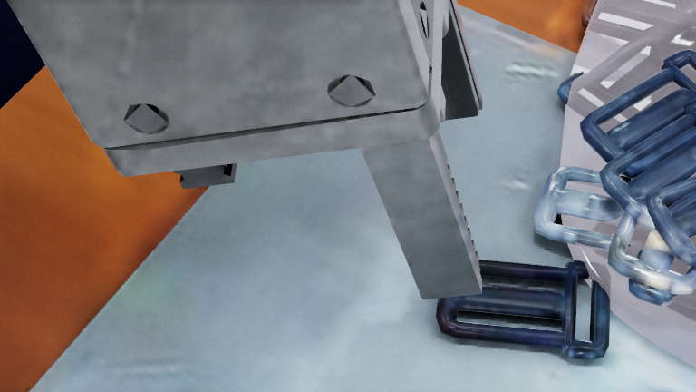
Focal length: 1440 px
[request] From the camera's point of view, is the point at (x=342, y=42) or the dark plastic buckle at (x=506, y=294) farther away? Answer in a sentence.
[reply] The dark plastic buckle at (x=506, y=294) is farther.
[request] In this picture, how far from the camera is the point at (x=240, y=201)? Answer in a sentence.
[reply] I'd say 394 mm.
[request] Does the point at (x=659, y=203) sit beyond the 720 mm mark from the camera? True or false?
[reply] false
[request] Tell me the distance from the viewpoint to the point at (x=675, y=61). Answer in a sentence.
[reply] It's 397 mm away.
[request] From where this photo was taken, how far away is the point at (x=375, y=204)? Tell me briefly.
[reply] About 393 mm.
[request] Tell me how far into the scene the point at (x=178, y=296) sits, measured from the camera. Tell me briefly.
[reply] 375 mm from the camera.
